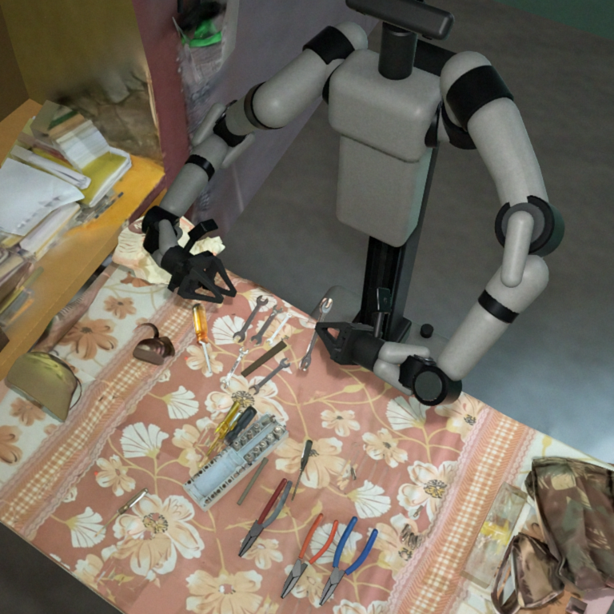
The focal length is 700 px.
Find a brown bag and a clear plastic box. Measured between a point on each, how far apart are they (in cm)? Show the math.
Brown bag: at (581, 540), depth ~ 115.0 cm
Clear plastic box: at (478, 560), depth ~ 117.4 cm
Offset in the image plane ~ 16.8 cm
Depth offset = 117.4 - 115.0 = 2.4 cm
Distance = sqrt(offset in the image plane**2 + depth offset**2) = sqrt(16.8**2 + 2.4**2) = 17.0 cm
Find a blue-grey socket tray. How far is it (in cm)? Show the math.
Location: (219, 484)
Edges: (192, 499), (279, 423)
Apparent size = sqrt((279 - 192)**2 + (499 - 423)**2) = 116 px
Real size ~ 20.8 cm
Depth = focal length * real size / apparent size = 700 * 20.8 / 116 = 125.5 cm
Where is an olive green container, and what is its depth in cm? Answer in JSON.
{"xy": [35, 372], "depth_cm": 131.6}
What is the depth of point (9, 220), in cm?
185.4
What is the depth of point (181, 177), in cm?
146.2
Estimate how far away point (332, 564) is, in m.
1.19
